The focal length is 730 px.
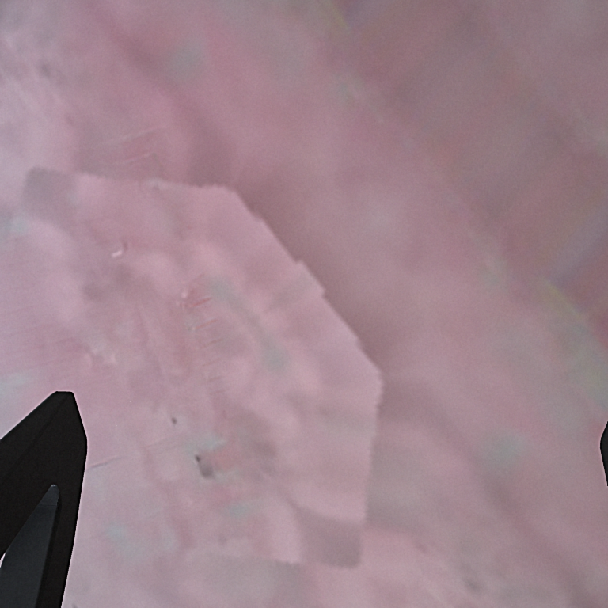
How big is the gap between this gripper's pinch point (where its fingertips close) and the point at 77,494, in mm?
47

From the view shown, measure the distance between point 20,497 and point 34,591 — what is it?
0.018m

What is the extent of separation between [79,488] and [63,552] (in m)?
0.011

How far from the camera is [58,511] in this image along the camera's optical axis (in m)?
0.112

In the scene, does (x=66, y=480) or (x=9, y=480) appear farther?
(x=66, y=480)

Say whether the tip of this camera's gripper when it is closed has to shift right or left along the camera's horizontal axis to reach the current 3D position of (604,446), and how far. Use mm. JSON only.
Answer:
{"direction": "right", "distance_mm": 45}

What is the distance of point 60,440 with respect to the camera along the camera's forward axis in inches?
4.43

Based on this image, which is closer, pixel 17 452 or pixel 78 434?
pixel 17 452

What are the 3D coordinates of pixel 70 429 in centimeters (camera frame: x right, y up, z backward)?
(-3.8, -2.0, -11.7)

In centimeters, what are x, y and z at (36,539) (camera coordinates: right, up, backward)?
(-4.1, -3.6, -11.0)

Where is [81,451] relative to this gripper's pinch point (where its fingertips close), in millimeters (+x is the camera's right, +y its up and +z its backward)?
(-45, -6, 0)

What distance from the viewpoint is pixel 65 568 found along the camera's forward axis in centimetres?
11.6

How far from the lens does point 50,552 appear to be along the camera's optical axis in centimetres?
10.9

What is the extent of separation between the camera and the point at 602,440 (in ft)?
0.412

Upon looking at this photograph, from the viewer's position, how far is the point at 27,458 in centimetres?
10.0

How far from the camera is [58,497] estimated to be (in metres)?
0.113

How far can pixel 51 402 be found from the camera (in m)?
0.113

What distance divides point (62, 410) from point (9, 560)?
2.3cm

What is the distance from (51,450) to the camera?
0.108m

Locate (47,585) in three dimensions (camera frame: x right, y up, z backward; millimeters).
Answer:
(-38, -42, -109)
